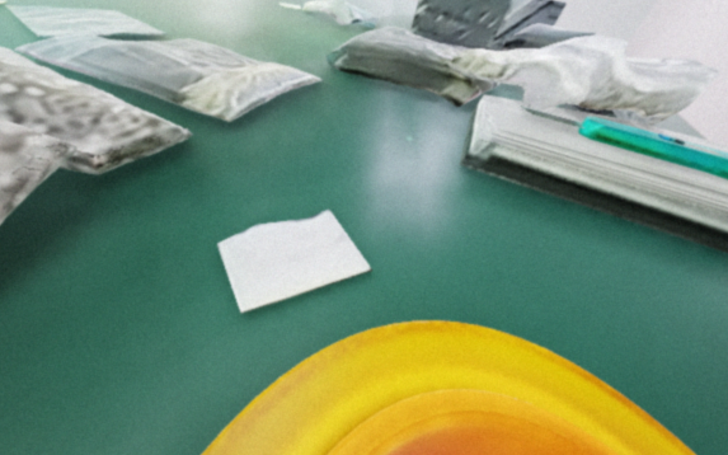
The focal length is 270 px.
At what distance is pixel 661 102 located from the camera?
0.250 metres

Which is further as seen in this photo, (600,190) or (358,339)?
(600,190)

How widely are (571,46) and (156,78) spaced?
1.224ft

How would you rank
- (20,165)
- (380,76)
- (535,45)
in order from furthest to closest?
1. (535,45)
2. (380,76)
3. (20,165)

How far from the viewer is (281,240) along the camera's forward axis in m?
0.134

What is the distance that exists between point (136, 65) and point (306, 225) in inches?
9.61

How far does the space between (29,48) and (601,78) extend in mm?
522

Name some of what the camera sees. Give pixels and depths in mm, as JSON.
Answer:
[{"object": "teal utility knife", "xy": [646, 146], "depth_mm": 227}, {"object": "white paper scrap", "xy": [303, 257], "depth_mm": 129}, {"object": "clear plastic bag", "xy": [88, 18], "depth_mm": 338}]

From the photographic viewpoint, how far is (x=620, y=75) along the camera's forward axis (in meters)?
0.257

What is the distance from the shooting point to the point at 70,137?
13.3cm

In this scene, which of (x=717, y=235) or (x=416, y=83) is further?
(x=416, y=83)

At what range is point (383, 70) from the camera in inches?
13.30

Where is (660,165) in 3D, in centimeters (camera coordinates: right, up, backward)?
(23.5, 4.9, -22.1)

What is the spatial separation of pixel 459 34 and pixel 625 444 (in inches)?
20.43

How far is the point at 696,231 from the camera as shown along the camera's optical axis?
191mm

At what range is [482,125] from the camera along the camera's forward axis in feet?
0.742

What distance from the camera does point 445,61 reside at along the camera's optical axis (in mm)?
314

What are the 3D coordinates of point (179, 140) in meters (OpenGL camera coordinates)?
(-0.120, 0.057, -0.171)
